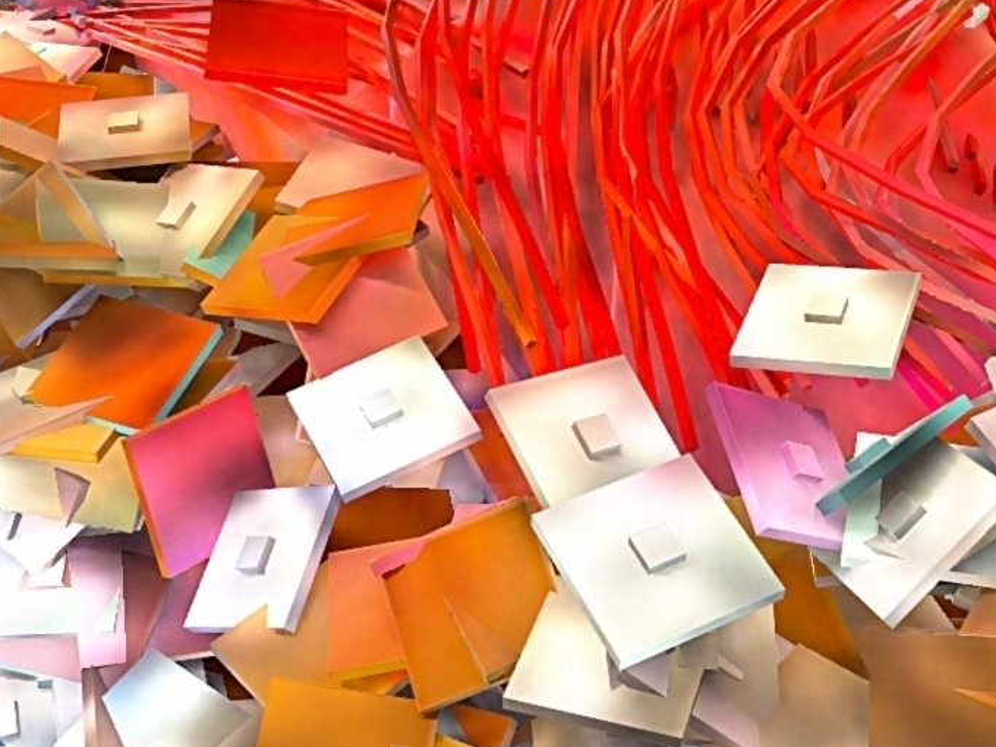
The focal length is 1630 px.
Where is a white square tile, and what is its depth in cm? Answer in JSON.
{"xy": [359, 447], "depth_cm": 23.5}
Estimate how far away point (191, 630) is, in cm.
23.7
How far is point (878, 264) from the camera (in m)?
0.253
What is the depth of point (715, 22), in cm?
30.1
